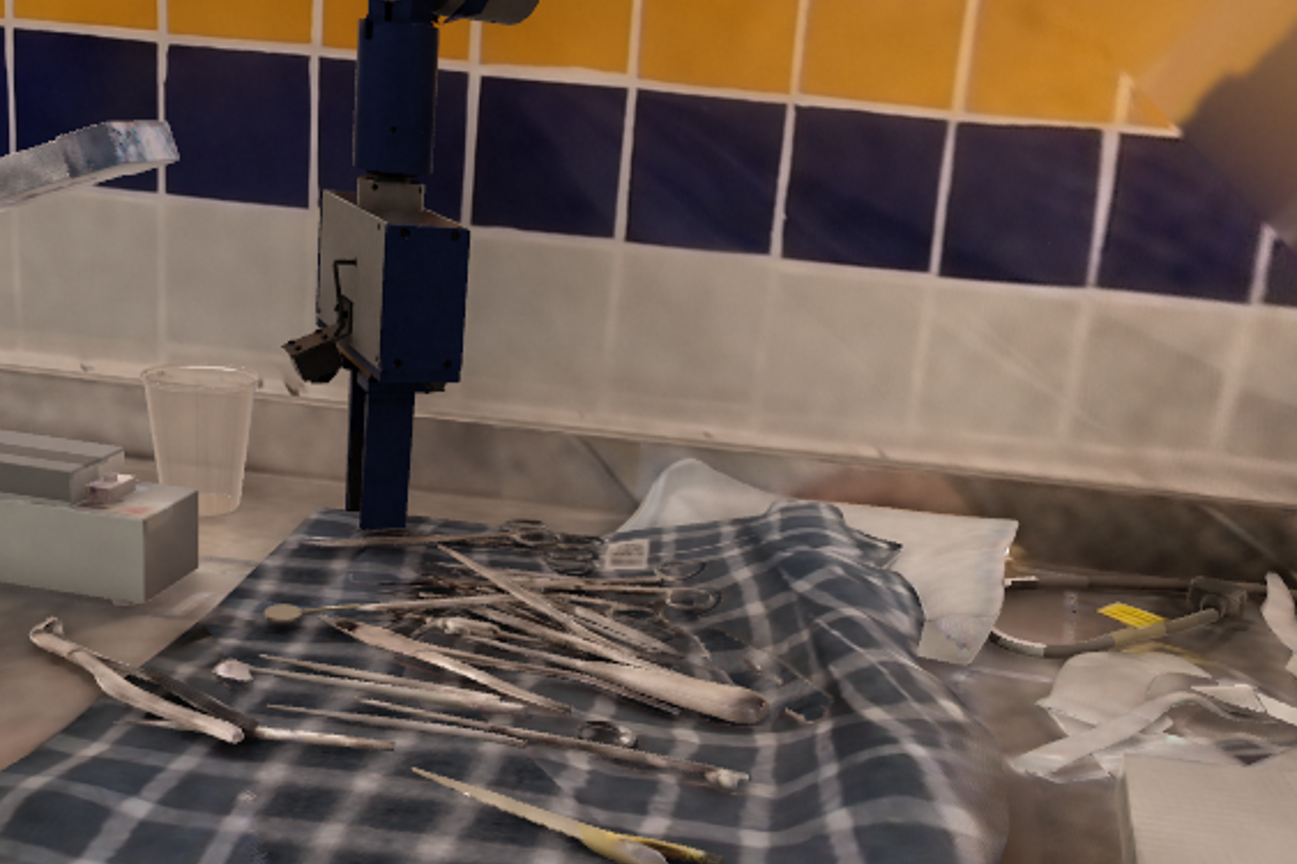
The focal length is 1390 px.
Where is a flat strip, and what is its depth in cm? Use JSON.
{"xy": [1074, 747], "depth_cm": 66.3}
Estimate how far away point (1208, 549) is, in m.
0.93
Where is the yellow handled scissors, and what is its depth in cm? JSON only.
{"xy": [639, 849], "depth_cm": 53.0}
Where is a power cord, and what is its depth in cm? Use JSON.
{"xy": [1210, 590], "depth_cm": 87.1}
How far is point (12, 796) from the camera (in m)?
0.53
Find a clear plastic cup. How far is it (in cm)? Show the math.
Pixel: (208, 445)
Edge pixels: (152, 438), (248, 438)
Size in the image = 248 - 152 = 96 px
Physical size ≈ 5.7 cm
Distance from the camera = focal length · physical size / size in the image = 1390 · 5.7 / 96 = 82.5 cm
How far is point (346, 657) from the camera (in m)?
0.69
